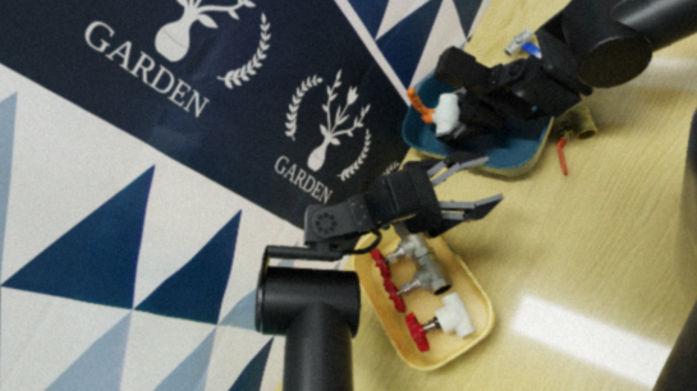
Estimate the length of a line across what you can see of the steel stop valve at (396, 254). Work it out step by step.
Physical span ≈ 9.7 cm
Endpoints: (376, 266), (425, 239)
Span in pixels = √((425 − 376)² + (266 − 239)²) = 56 px
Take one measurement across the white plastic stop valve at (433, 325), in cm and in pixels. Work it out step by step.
Physical span ≈ 9.5 cm
Endpoints: (411, 337), (466, 310)
Span in pixels = √((466 − 411)² + (337 − 310)²) = 61 px
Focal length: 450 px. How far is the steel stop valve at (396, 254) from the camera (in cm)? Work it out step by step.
Distance from the camera = focal length × physical span / span in pixels = 450 × 9.7 / 56 = 77.9 cm
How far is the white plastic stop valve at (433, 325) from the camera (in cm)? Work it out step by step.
Distance from the camera = focal length × physical span / span in pixels = 450 × 9.5 / 61 = 70.1 cm
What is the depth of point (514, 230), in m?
0.735
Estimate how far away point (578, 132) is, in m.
0.709
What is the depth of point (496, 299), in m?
0.712
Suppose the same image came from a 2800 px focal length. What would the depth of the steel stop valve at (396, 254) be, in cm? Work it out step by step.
Distance from the camera = focal length × physical span / span in pixels = 2800 × 9.7 / 56 = 485.0 cm
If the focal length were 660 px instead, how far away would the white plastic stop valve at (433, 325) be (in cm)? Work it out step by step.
Distance from the camera = focal length × physical span / span in pixels = 660 × 9.5 / 61 = 102.8 cm
